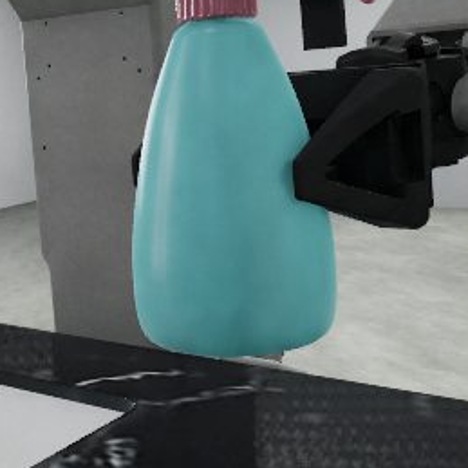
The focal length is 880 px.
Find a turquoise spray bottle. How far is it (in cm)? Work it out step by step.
Position in the image: (235, 279)
Edges: (215, 18), (241, 357)
Apparent size = sqrt((241 - 215)^2 + (357 - 18)^2) = 340 px
Physical size: about 12.7 cm
Distance = focal length * physical size / apparent size = 880 * 12.7 / 340 = 32.9 cm
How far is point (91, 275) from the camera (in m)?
0.948
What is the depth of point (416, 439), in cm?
45.8
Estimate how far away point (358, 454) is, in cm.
44.7
